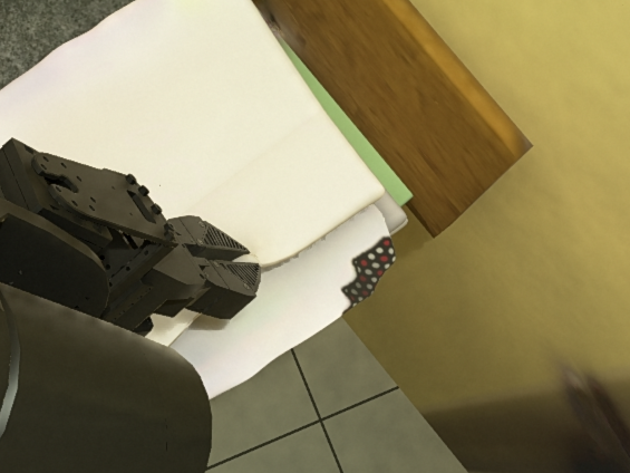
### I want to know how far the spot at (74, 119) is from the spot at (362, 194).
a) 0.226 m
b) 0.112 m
a

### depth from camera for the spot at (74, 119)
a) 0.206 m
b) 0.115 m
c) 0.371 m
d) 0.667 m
d

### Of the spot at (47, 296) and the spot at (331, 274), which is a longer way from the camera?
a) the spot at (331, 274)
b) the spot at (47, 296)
a

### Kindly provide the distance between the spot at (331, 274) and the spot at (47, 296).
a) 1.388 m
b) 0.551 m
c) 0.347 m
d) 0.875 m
c

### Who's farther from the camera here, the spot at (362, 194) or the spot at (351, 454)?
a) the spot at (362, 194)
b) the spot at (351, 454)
b

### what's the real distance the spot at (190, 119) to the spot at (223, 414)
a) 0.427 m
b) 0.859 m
b

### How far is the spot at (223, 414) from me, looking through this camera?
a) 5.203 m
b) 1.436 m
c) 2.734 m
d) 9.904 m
b

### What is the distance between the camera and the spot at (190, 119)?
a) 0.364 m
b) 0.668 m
b

